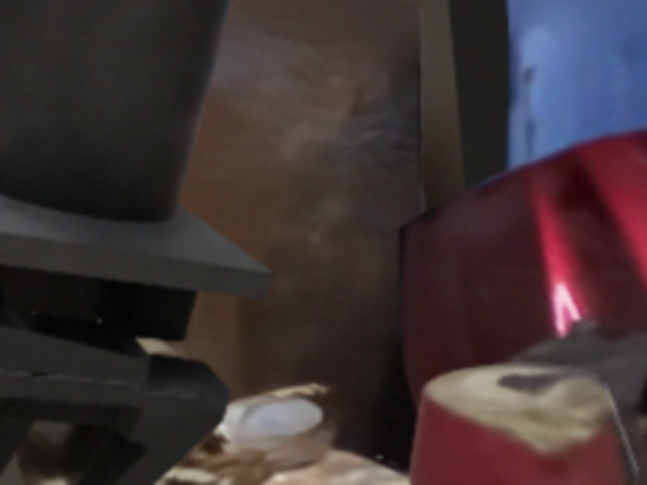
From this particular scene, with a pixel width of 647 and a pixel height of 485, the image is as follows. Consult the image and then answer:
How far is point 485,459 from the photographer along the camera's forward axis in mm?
285

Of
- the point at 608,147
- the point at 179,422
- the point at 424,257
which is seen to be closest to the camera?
the point at 179,422

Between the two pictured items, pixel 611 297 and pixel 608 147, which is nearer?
pixel 611 297

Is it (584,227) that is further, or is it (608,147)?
(608,147)

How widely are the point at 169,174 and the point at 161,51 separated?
0.090 ft

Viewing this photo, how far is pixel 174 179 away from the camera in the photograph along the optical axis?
0.660 ft

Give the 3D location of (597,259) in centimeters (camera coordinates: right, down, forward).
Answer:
(14.5, 1.0, 51.2)

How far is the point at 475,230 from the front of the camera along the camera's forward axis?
0.501 meters

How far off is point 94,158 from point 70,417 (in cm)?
5.4

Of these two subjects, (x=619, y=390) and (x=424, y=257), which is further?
(x=424, y=257)

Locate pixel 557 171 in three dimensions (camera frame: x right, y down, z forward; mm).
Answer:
(132, -40, 547)

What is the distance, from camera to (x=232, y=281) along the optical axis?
0.181 m

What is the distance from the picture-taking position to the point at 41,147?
0.590ft

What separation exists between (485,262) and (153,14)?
33.6 centimetres

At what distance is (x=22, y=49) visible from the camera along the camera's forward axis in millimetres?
177

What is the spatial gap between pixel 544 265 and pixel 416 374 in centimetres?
12.9

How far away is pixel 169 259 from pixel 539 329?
0.310 metres

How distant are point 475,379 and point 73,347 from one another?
0.598ft

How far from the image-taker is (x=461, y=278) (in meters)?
0.472

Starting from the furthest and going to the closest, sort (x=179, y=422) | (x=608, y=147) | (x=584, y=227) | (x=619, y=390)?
(x=608, y=147), (x=584, y=227), (x=619, y=390), (x=179, y=422)

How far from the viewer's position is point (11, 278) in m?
0.238

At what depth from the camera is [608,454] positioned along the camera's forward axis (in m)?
0.289

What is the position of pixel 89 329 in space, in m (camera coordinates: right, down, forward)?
(-0.049, 0.018, 0.189)
